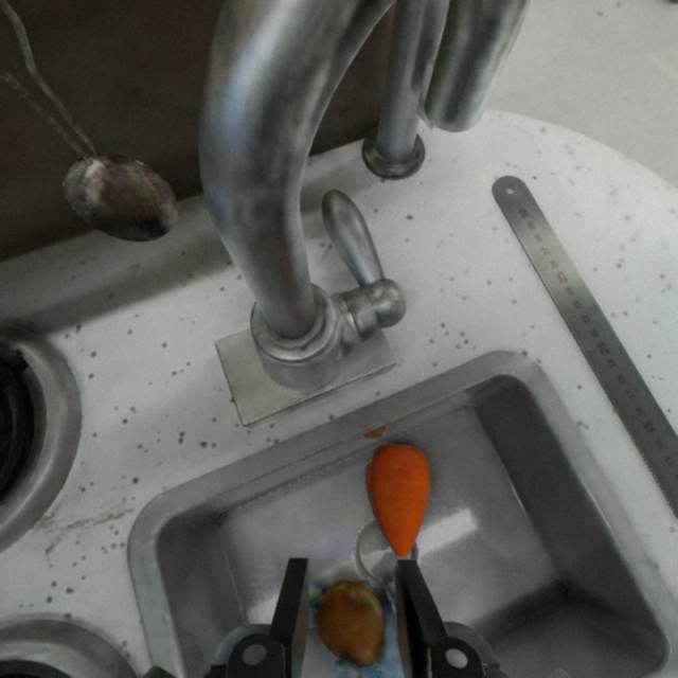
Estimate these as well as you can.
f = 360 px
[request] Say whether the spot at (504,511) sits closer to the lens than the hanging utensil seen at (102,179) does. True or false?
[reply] false
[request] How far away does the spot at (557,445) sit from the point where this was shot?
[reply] 8.1 inches
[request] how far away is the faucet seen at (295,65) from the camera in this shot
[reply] 1.9 inches
